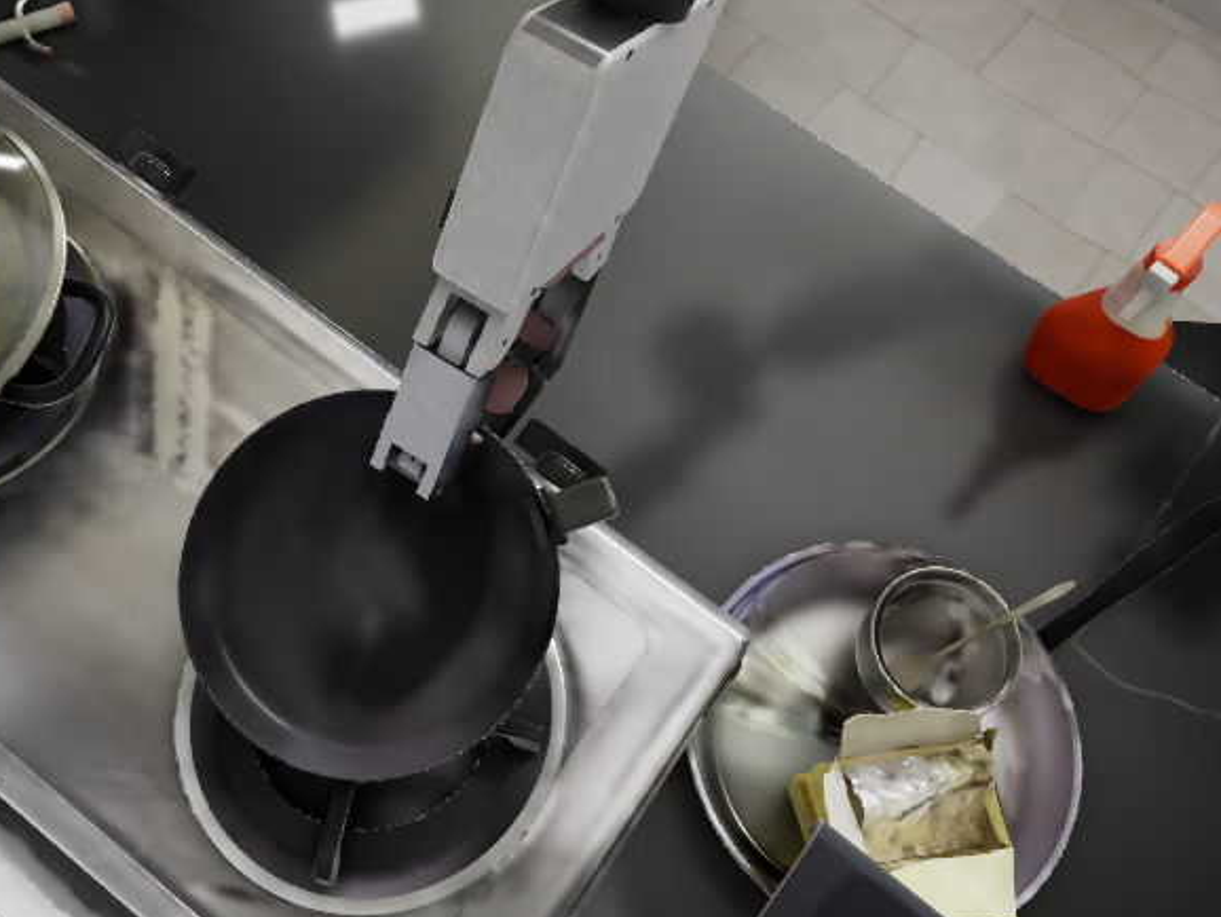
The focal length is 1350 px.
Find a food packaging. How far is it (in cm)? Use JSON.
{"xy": [892, 829], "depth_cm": 75.7}
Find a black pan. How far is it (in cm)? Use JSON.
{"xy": [305, 571], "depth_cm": 72.0}
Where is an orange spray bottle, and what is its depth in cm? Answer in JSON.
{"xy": [1103, 372], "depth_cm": 96.6}
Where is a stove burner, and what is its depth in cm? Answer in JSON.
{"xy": [463, 806], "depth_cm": 71.5}
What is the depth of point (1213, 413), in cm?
101.5
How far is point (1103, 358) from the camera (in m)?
0.95
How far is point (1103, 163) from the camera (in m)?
2.13
